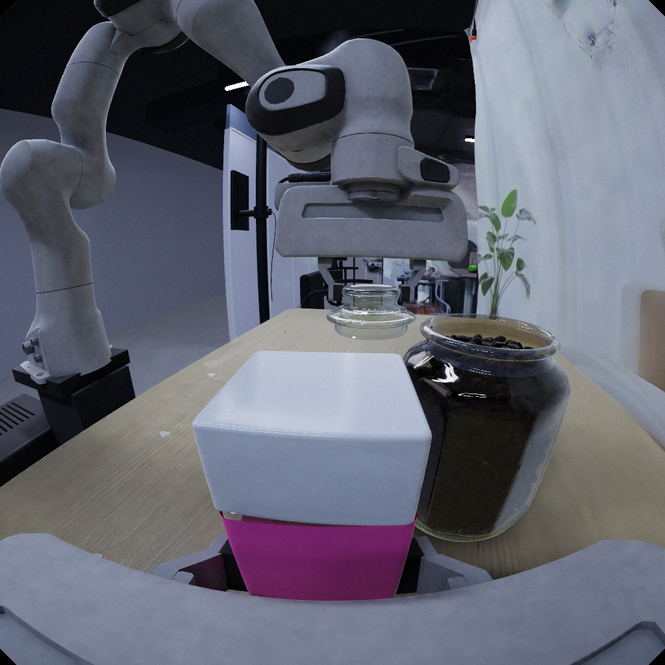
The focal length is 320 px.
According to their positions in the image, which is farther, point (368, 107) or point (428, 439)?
point (368, 107)

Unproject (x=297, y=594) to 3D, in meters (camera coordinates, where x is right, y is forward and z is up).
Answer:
(-0.012, 0.082, -0.090)

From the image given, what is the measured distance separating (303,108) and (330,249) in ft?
0.475

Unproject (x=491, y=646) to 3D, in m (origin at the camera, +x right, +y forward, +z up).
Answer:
(0.032, 0.035, -0.063)

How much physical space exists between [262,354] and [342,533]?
68mm

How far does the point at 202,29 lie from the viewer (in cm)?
25.0

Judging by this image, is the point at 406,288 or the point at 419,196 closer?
the point at 419,196

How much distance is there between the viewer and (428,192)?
27.9 cm

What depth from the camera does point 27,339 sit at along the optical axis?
385mm

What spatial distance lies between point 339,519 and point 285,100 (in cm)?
32.5

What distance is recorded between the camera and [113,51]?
10.94 inches

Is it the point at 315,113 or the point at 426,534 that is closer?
the point at 426,534

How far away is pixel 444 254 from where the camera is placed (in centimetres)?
30.3

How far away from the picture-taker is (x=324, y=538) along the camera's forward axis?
73 millimetres

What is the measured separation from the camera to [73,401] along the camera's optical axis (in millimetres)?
369

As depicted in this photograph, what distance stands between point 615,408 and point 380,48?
1.759ft

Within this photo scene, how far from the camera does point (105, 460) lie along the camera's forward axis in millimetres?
244
